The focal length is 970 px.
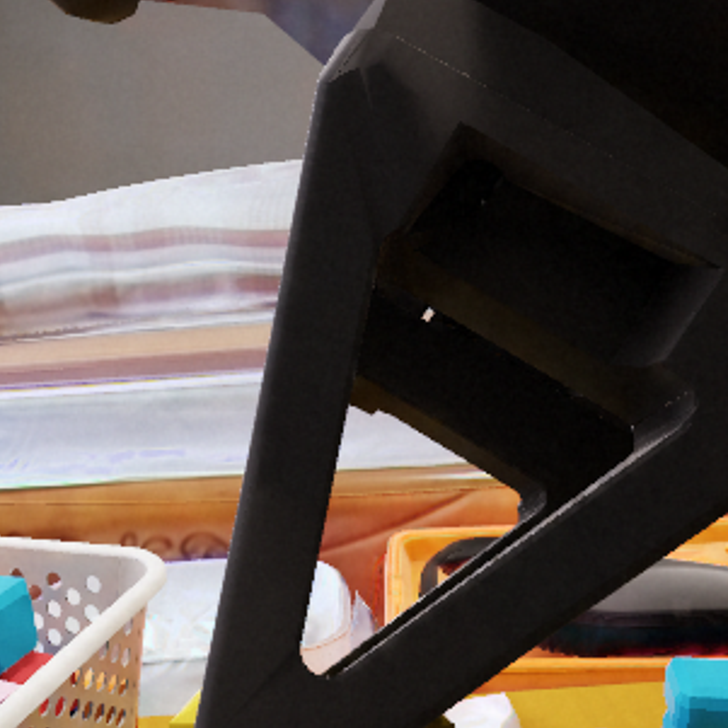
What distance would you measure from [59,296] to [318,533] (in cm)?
94.0

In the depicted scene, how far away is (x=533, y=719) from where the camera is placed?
1.601ft

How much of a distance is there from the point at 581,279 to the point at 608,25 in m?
0.033

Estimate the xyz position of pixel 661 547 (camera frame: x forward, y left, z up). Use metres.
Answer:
(0.103, -0.030, -0.019)

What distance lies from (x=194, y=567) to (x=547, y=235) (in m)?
0.763

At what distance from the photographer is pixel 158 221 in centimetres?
104.0

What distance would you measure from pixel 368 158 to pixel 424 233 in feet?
0.034

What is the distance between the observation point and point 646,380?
0.108 meters

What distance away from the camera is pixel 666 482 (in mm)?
103

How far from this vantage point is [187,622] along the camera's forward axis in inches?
32.96

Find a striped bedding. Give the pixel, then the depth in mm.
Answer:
(182, 223), 1033 mm

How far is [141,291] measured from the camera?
1.004 m

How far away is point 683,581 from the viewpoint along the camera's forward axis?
0.613 m

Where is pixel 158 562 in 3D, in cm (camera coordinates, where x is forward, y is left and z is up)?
(42.3, 9.3, -8.9)

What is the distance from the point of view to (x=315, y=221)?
0.349 feet
